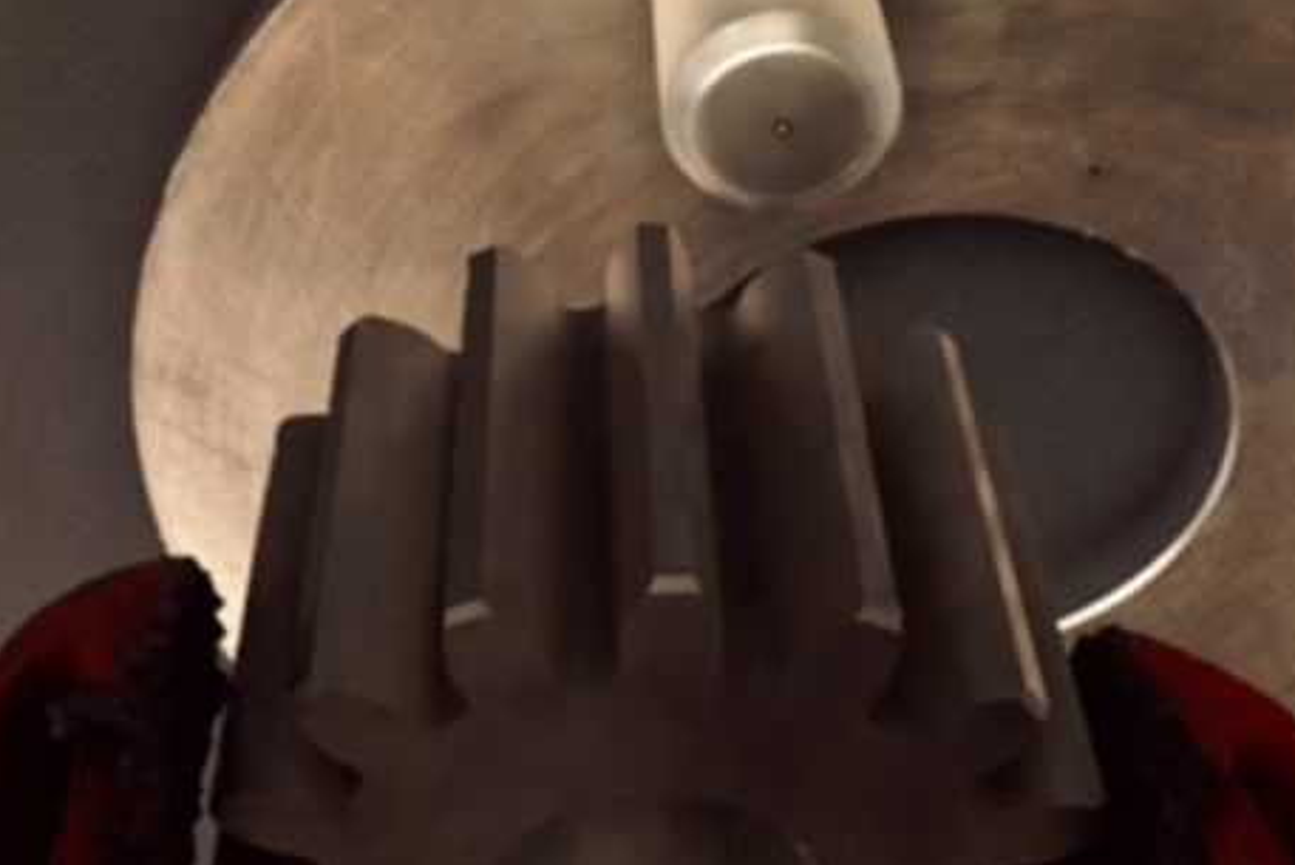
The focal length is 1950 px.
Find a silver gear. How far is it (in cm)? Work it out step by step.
Location: (692, 857)
Edge pixels: (232, 665), (1070, 665)
Apparent span = 1070 - 232 = 838 px
Real span ≈ 4.0 cm
Depth = focal length * real span / apparent span = 1950 * 4.0 / 838 = 9.3 cm
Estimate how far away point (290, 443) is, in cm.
10.6
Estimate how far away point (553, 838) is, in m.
0.101
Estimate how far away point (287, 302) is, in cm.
16.0
